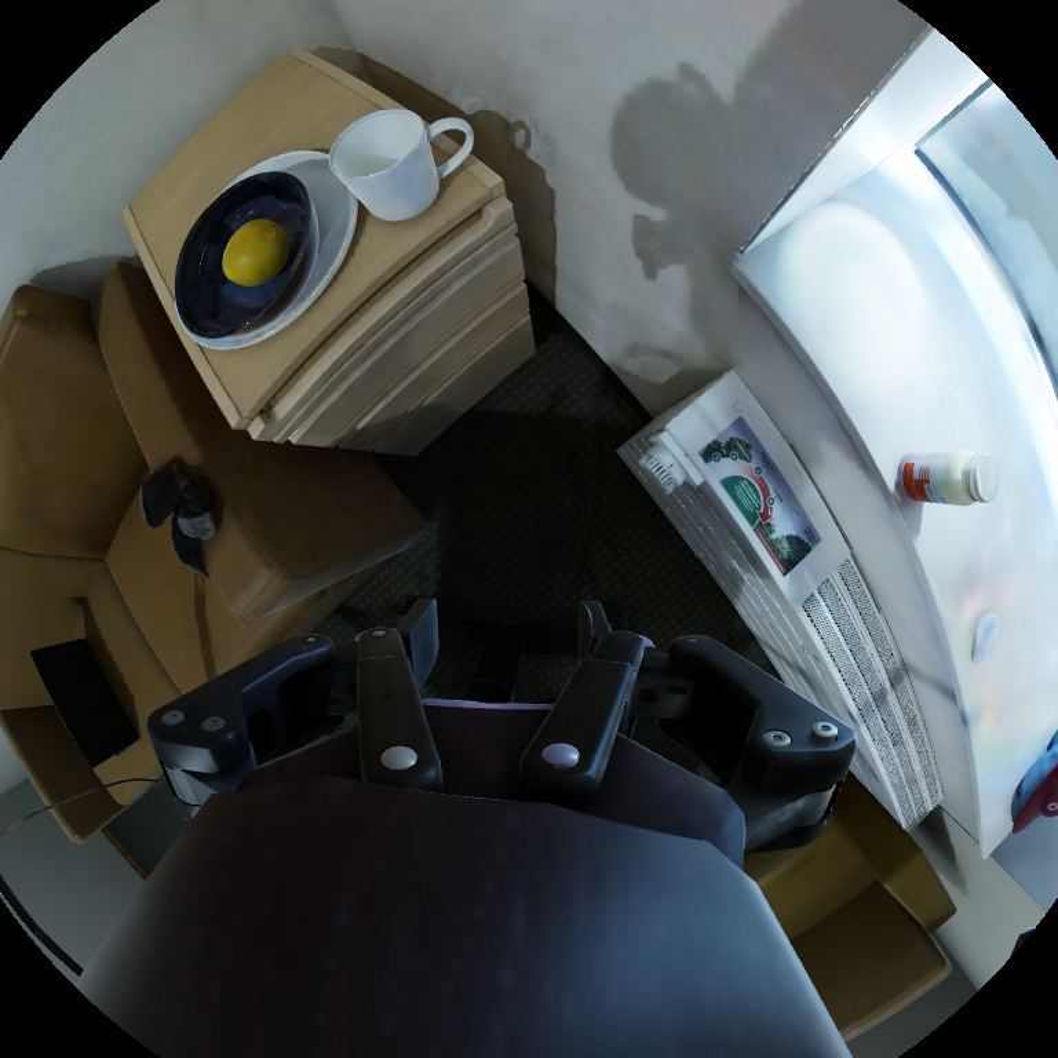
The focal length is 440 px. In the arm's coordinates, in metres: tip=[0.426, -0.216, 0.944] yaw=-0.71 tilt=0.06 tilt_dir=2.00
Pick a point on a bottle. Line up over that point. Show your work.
Bottle: pixel (969, 474)
Going straight down, the gripper lands at: (547, 495)
Gap right in the picture ≈ 0.361 m
Gap up in the picture ≈ 0.071 m
Picture right, in the arm's axes = (cos(yaw), sin(yaw)) = (cos(-0.71), sin(-0.71)) = (0.758, -0.652)
Picture up, in the arm's axes = (-sin(yaw), cos(yaw)) = (0.652, 0.758)
Move = gap right × picture right + gap up × picture up = 0.361 × (0.758, -0.652) + 0.071 × (0.652, 0.758) = (0.320, -0.182) m
Goal = tip + move = (0.426, -0.216) + (0.320, -0.182) = (0.746, -0.398) m
Length of the move = √(0.320² + (-0.182)²) = 0.368 m
Already lined up (within 0.02 m)? 0.368 ≥ 0.02, so no
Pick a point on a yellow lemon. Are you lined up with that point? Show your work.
Yellow lemon: pixel (241, 258)
Going straight down, the gripper lands at: (547, 495)
Gap right in the picture ≈ -0.275 m
Gap up in the picture ≈ 0.273 m
Picture right, in the arm's axes = (cos(yaw), sin(yaw)) = (cos(-0.71), sin(-0.71)) = (0.758, -0.652)
Picture up, in the arm's axes = (-sin(yaw), cos(yaw)) = (0.652, 0.758)
Move = gap right × picture right + gap up × picture up = -0.275 × (0.758, -0.652) + 0.273 × (0.652, 0.758) = (-0.030, 0.386) m
Goal = tip + move = (0.426, -0.216) + (-0.030, 0.386) = (0.396, 0.170) m
Length of the move = √((-0.030)² + 0.386²) = 0.387 m
Lined up (within 0.02 m)? 0.387 ≥ 0.02, so no
